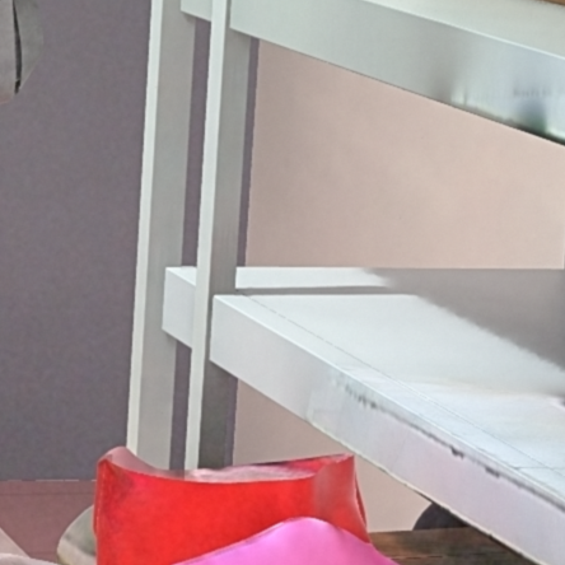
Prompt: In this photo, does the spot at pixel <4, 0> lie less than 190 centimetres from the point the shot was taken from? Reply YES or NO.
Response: NO.

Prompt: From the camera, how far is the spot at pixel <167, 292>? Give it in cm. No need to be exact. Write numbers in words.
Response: Four hundred twelve centimetres.

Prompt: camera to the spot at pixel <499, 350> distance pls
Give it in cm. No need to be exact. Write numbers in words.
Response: Three hundred seventy-three centimetres.

